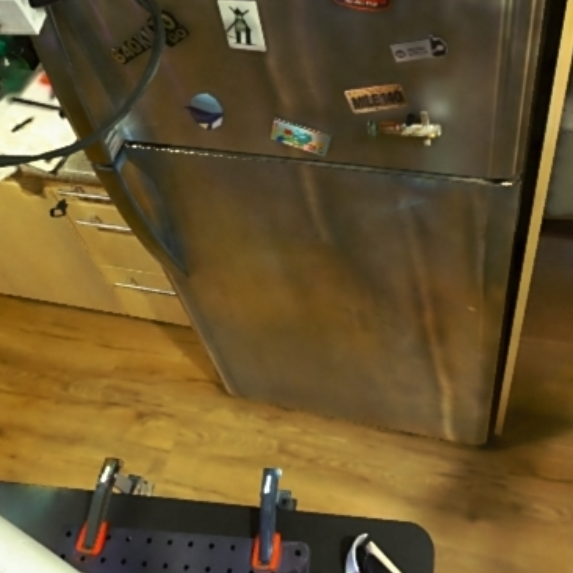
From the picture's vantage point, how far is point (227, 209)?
1.412m

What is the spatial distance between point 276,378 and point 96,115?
0.999m

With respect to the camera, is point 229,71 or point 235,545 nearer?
point 235,545

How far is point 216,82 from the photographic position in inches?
44.02

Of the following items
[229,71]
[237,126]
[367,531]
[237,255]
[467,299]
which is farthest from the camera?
[237,255]

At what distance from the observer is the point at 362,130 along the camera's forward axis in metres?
1.124

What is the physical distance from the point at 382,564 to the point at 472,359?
900 millimetres

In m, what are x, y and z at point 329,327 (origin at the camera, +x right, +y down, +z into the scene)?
(0.097, 0.091, 1.720)

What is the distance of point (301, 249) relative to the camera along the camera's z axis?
1465mm

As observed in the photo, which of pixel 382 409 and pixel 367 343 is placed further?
pixel 382 409

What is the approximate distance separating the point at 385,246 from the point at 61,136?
90.6cm

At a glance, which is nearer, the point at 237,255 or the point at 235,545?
the point at 235,545

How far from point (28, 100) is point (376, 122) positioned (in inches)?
45.28

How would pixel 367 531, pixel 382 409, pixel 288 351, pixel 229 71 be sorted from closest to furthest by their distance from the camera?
pixel 367 531, pixel 229 71, pixel 288 351, pixel 382 409

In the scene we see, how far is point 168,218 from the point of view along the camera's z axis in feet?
4.920

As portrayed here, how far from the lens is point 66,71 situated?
1121mm

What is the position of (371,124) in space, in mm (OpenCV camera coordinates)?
(123, -233, 1067)

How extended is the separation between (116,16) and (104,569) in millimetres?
727

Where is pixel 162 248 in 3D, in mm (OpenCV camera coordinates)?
(-252, -80, 1538)

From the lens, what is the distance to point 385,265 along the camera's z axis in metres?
1.431

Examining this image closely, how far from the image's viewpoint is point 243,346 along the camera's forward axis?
1942 mm

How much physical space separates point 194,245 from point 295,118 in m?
0.498

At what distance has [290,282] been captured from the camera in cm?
158.9
